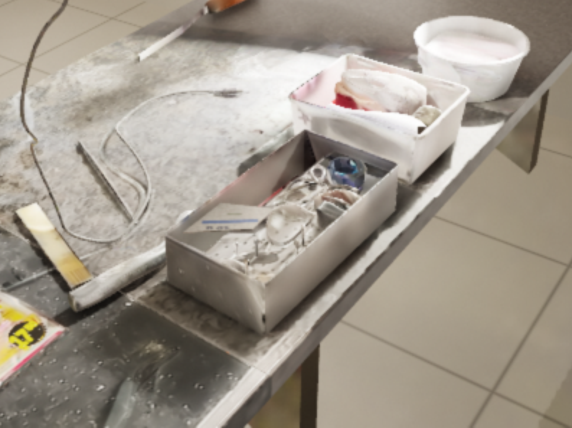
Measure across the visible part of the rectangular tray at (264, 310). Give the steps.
True span ≈ 11.6 cm
Edge pixels: (239, 177), (330, 272)
Apparent span = √((330 - 239)² + (272 - 177)²) = 132 px
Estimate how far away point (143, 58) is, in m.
1.123
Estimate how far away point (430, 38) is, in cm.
105.3
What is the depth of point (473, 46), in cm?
102.0
